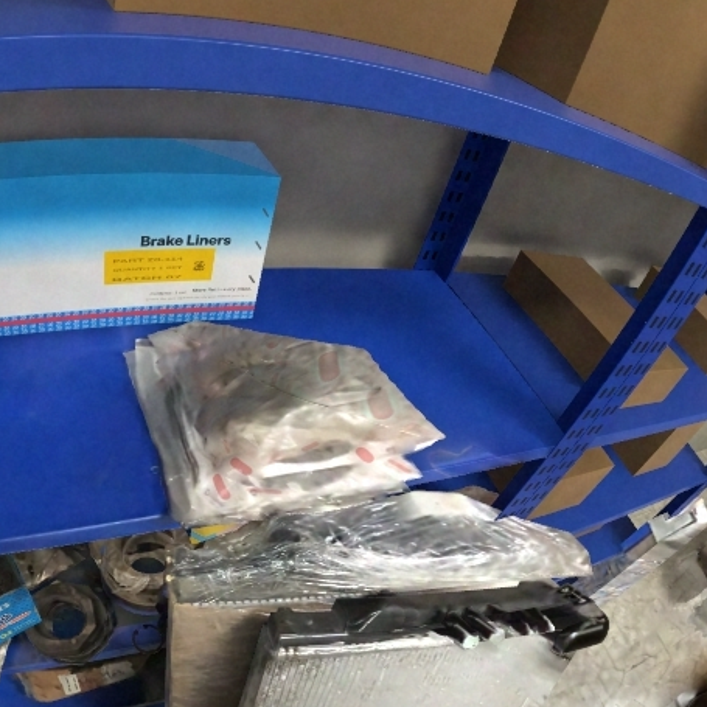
(1) Which lies at the greater depth: the spot at pixel (277, 47) or the spot at pixel (238, 393)?
A) the spot at pixel (277, 47)
B) the spot at pixel (238, 393)
Solution: B)
(2) Which is farther from the spot the photo was taken from, the spot at pixel (17, 109) or the spot at pixel (561, 449)?
A) the spot at pixel (17, 109)
B) the spot at pixel (561, 449)
Solution: B)
(3) Is the spot at pixel (299, 86) nearer than 200 millimeters to the camera or not?
A) No
B) Yes
Solution: A)
(4) How far away does the spot at pixel (163, 216) sit from the point where this was shot?
A) 586 millimeters
B) 1003 millimeters
C) 343 millimeters
Solution: A)
(5) Depth of the spot at pixel (182, 185) from the viewer?
A) 206 millimeters
B) 344 millimeters
C) 958 millimeters
D) 574 millimeters
Solution: D)
(6) Checking: how far is the spot at pixel (299, 86) from the spot at pixel (182, 185)?
A) 343 millimeters
B) 719 millimeters
Solution: A)
